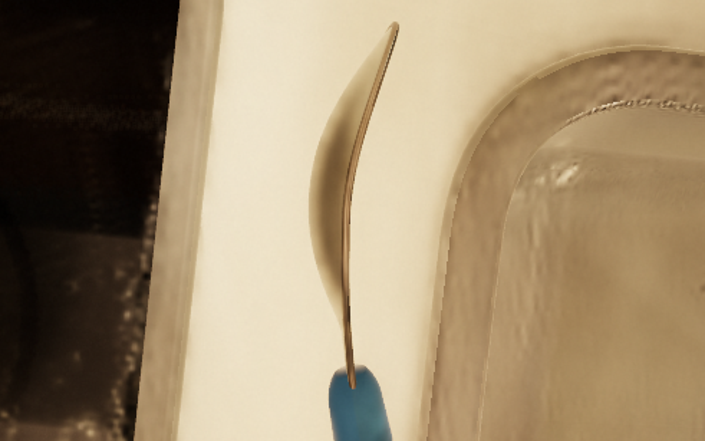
Operator: Estimate the distance between the camera and the surface at column 204, row 295. Give it in centimeters.
Robot: about 20.6 cm
Operator: How far is the surface at column 204, row 295 to the surface at column 274, row 154? Give it in centimeters.
Robot: about 3.2 cm
Operator: What's the distance from my viewpoint to the surface at column 537, row 408? Give it in centimeters.
Robot: about 27.7 cm
Operator: between the surface at column 583, row 227 and the surface at column 274, row 154 which is further from camera
Robot: the surface at column 583, row 227
Operator: Estimate, in the real 3D scene, the distance from the surface at column 537, row 408 to the surface at column 608, row 78. Give it in centimeters.
Robot: about 10.9 cm
Operator: I'd like to know the distance between the surface at column 672, row 62 and the surface at column 583, row 227. Give it in centimeters.
Robot: about 7.9 cm
Operator: So how far away from us is the surface at column 276, row 75 in this picture? Give it in centimeters.
Robot: about 20.5 cm
Operator: Compute the depth of the surface at column 672, row 62 in camera coordinates. Give it in centimeters.
Robot: about 20.4 cm
